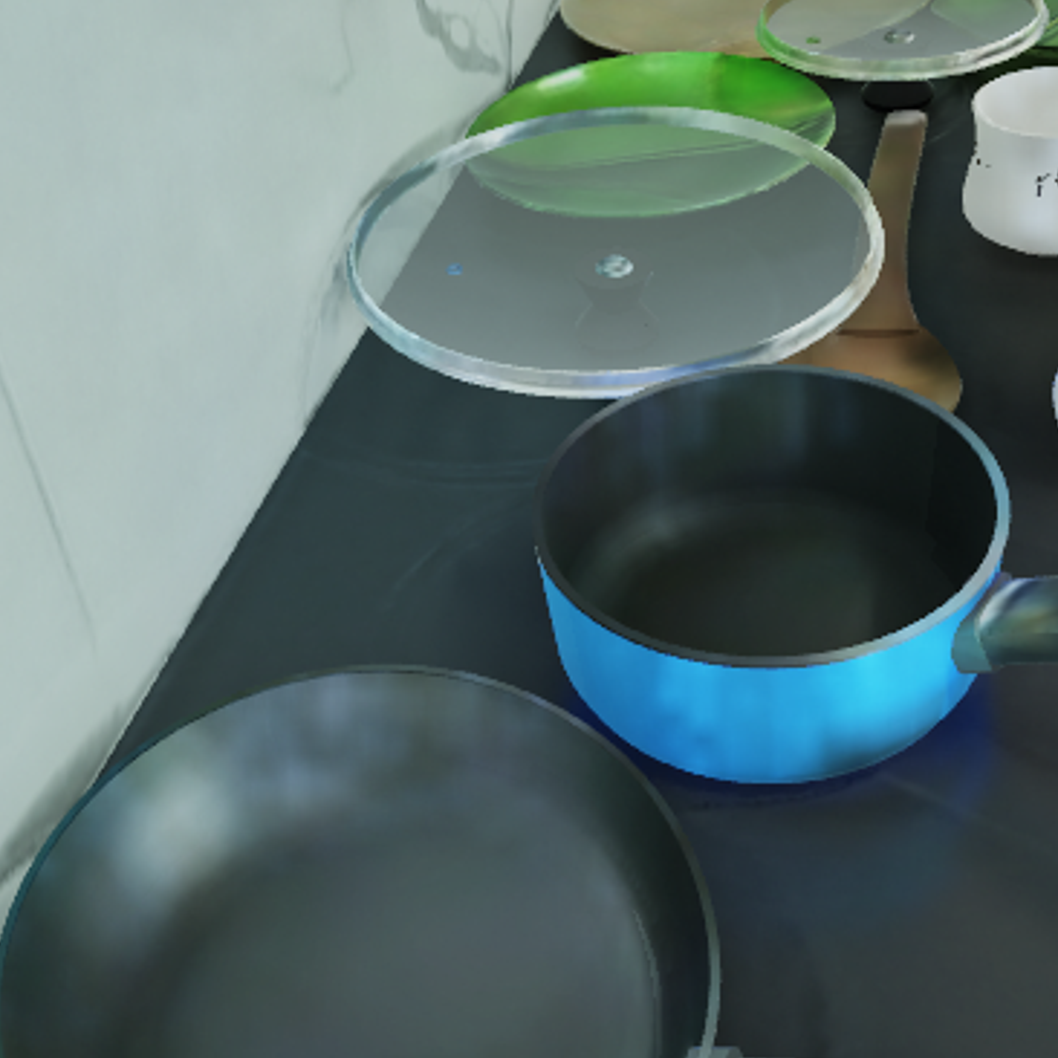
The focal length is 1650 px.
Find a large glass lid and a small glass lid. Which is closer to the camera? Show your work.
Large glass lid: at (559, 218), depth ≈ 74.4 cm
Small glass lid: at (842, 7), depth ≈ 89.6 cm
Compare the depths: 74.4 < 89.6
Answer: large glass lid
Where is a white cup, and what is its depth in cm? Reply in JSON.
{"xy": [1030, 163], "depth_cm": 70.0}
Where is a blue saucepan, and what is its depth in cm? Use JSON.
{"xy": [779, 602], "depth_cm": 57.3}
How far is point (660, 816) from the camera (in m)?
0.47
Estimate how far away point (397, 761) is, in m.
0.52
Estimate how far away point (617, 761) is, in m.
0.49
